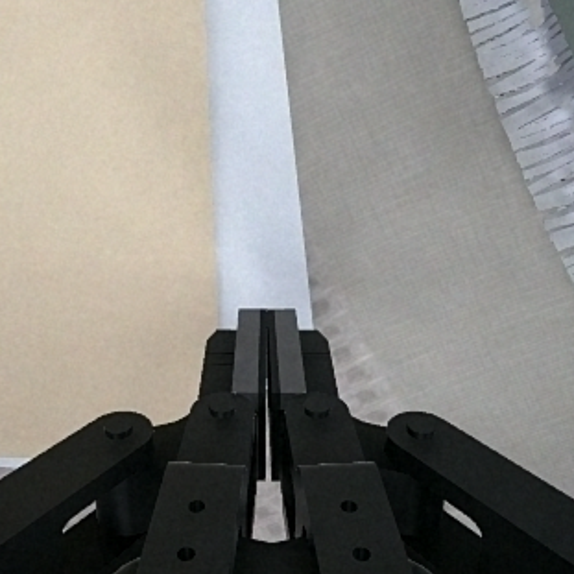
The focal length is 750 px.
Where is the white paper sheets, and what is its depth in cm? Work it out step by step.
Position in the image: (246, 274)
Edge pixels: (208, 89), (287, 86)
Size in pixels = sqrt((287 - 208)^2 + (89 - 86)^2) = 79 px
Physical size: about 1.9 cm
Depth = focal length * physical size / size in pixels = 750 * 1.9 / 79 = 18.0 cm
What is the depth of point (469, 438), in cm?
13.0
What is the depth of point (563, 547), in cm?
10.8
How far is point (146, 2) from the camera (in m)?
0.17
